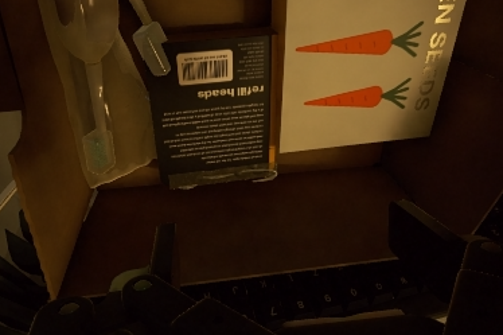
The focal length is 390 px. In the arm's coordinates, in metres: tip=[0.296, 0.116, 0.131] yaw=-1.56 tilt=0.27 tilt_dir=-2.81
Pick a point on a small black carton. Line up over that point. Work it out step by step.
Small black carton: pixel (207, 77)
Where the gripper would land: (229, 120)
Gap right in the image ≈ -0.013 m
Gap up in the image ≈ 0.031 m
Image right, in the arm's axes = (cos(yaw), sin(yaw)) = (cos(-1.56), sin(-1.56)) = (0.011, -1.000)
Image up, in the arm's axes = (-sin(yaw), cos(yaw)) = (1.000, 0.011)
Move = gap right · image right + gap up · image up = -0.013 · (0.011, -1.000) + 0.031 · (1.000, 0.011) = (0.031, 0.013) m
Goal = tip + move = (0.296, 0.116) + (0.031, 0.013) = (0.327, 0.129) m
Distance to move = √(0.031² + 0.013²) = 0.034 m
Lined up to begin with (within 0.02 m)? 0.034 ≥ 0.02, so no
